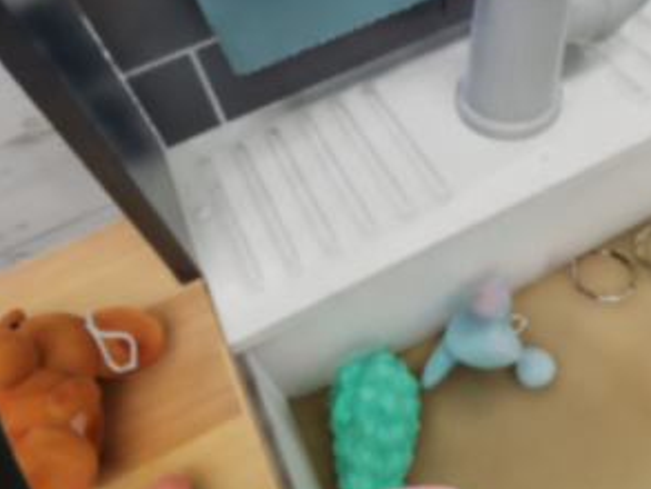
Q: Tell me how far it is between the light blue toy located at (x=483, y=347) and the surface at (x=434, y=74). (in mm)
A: 142
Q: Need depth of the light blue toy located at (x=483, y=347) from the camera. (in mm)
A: 284
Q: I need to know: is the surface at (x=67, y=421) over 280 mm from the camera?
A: no
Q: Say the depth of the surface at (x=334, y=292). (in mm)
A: 232
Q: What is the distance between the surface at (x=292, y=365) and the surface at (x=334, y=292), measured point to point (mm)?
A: 65
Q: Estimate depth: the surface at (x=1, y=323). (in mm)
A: 224
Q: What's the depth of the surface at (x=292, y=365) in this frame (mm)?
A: 281
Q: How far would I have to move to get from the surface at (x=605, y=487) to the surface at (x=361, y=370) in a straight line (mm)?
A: 121
